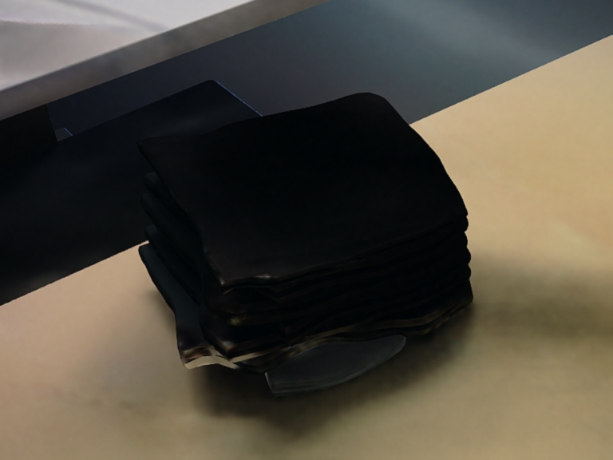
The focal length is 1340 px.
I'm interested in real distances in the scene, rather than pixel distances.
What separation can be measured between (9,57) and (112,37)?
0.307ft

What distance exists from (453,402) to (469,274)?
0.101 m

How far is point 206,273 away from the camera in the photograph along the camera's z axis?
84.3cm

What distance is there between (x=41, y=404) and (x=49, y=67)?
15.05 inches

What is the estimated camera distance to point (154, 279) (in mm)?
928

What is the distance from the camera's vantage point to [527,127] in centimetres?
107.6

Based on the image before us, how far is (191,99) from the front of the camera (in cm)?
160.5

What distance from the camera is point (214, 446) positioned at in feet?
2.710

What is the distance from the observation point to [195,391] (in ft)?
2.860

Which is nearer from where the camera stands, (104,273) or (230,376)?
(230,376)

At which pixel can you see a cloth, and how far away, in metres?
[323, 366], 0.859 metres

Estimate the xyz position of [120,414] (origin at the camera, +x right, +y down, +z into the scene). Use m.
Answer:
(-0.120, 0.119, 0.865)

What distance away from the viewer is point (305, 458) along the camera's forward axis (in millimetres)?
806

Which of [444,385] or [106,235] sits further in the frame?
[106,235]

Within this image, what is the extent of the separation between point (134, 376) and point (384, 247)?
20.2 centimetres

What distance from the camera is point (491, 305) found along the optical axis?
2.946 feet

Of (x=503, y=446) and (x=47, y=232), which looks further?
(x=47, y=232)

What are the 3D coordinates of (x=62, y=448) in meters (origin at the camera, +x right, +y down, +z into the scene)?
(-0.155, 0.138, 0.846)

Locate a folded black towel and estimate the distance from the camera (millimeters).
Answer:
(438, 243), 836 millimeters
